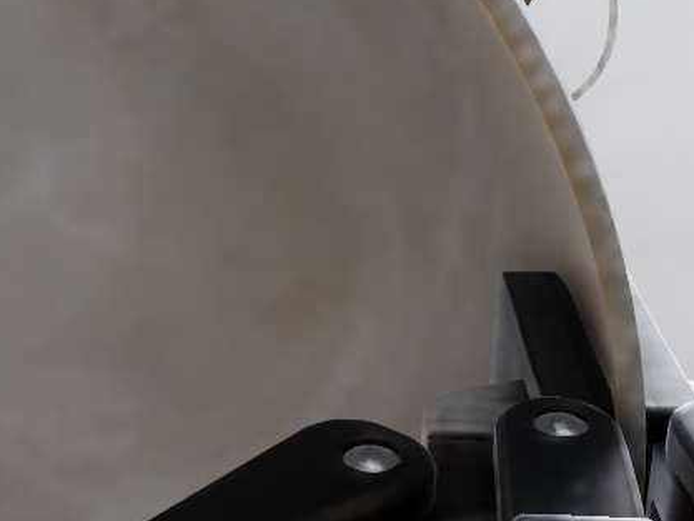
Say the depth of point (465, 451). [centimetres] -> approx. 12.9 centimetres
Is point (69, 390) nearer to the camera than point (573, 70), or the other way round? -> point (69, 390)
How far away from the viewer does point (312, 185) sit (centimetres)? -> approx. 19.8 centimetres
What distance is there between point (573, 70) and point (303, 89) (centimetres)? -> approx. 56.3 centimetres
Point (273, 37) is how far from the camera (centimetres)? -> approx. 19.1 centimetres
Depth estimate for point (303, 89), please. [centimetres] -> approx. 19.3 centimetres
